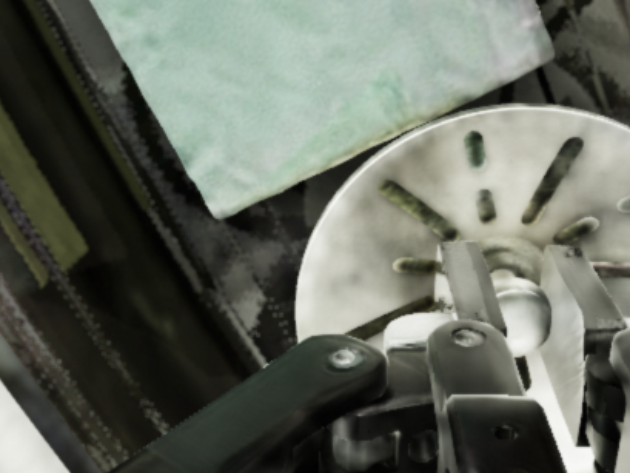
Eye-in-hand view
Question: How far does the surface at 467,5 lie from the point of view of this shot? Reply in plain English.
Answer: From the lens, the surface at 467,5 is about 0.16 m away.

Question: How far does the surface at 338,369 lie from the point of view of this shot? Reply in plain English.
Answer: From the lens, the surface at 338,369 is about 0.12 m away.

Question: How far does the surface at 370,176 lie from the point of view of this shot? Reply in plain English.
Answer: From the lens, the surface at 370,176 is about 0.16 m away.

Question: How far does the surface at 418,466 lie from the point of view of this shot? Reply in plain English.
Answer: From the lens, the surface at 418,466 is about 0.12 m away.

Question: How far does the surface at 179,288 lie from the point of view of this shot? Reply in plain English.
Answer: From the lens, the surface at 179,288 is about 0.19 m away.

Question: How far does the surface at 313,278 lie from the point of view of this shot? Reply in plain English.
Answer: From the lens, the surface at 313,278 is about 0.17 m away.

